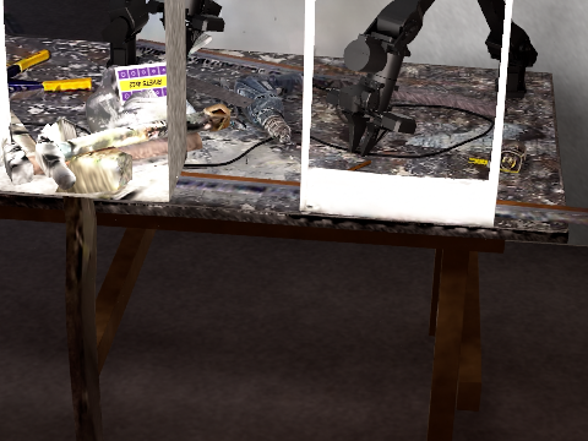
Depth reading at the grey power drill at pixel 272,116?
Answer:
278 cm
Who is nearer to the camera, pixel 96,393 or pixel 223,55?
Answer:
pixel 96,393
Camera distance of pixel 251,190?
Answer:
259 cm
Guess how far pixel 347,91 is from the lens.
Answer:
260 cm
How far is pixel 141,146 from the grey power drill at pixel 272,116?
Answer:
55 cm
Depth of pixel 71,199 from the viewer?
Answer:
240 cm
